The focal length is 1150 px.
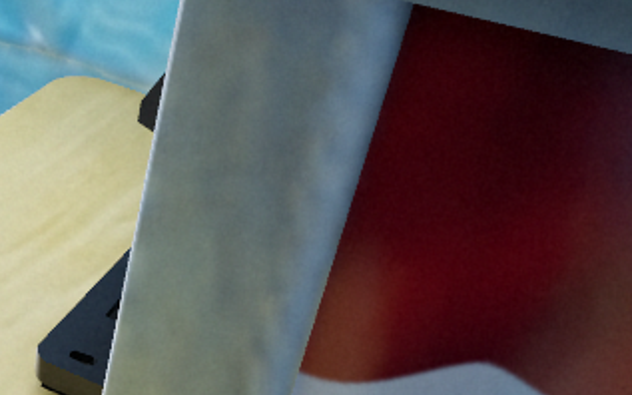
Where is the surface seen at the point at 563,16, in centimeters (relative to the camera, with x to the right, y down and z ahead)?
(1.8, -1.3, 8.9)

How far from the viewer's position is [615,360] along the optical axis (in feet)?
0.345

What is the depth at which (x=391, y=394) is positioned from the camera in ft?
0.353

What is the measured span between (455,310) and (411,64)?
23 mm

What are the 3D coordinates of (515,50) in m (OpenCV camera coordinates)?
(0.015, -0.011, 0.093)

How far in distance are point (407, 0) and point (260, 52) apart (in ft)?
0.038

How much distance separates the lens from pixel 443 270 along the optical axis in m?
0.102

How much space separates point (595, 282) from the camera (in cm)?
10.2

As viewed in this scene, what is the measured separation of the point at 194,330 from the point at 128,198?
450 millimetres

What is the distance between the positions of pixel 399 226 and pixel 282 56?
0.019 metres

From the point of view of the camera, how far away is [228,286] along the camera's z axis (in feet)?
0.328

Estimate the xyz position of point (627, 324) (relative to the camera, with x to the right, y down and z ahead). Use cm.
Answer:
(2.7, 1.1, 10.3)

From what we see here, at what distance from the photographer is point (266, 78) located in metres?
0.091

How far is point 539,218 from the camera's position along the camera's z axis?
9.9 centimetres

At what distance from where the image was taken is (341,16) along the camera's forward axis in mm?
89

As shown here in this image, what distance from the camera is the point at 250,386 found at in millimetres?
105
